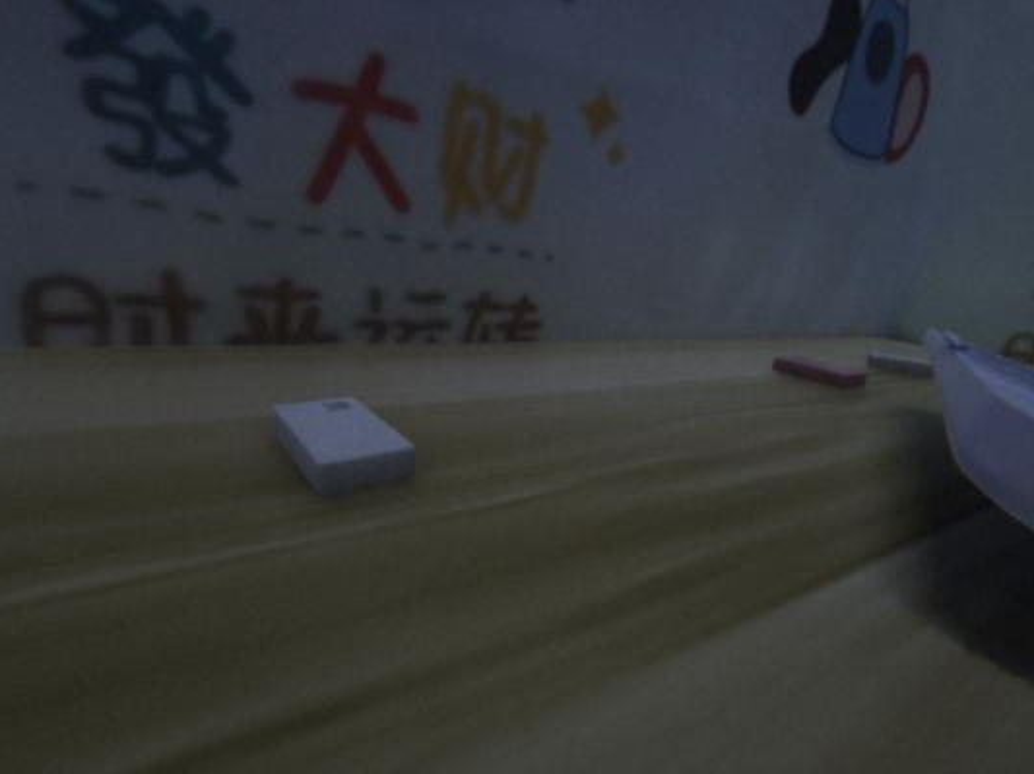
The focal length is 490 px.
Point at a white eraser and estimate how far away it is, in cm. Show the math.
Location: (340, 427)
Endpoints: (287, 451), (403, 438)
Apparent size = √((403 − 287)² + (451 − 438)²) = 117 px
Physical size ≈ 3.0 cm
Distance = focal length × physical size ÷ apparent size = 490 × 3.0 ÷ 117 = 12.6 cm
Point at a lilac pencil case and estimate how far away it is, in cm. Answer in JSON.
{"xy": [1021, 452], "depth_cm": 7.5}
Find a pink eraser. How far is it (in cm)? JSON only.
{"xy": [846, 375], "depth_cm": 27.0}
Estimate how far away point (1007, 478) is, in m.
0.076
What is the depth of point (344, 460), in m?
0.110
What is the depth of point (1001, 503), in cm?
7.8
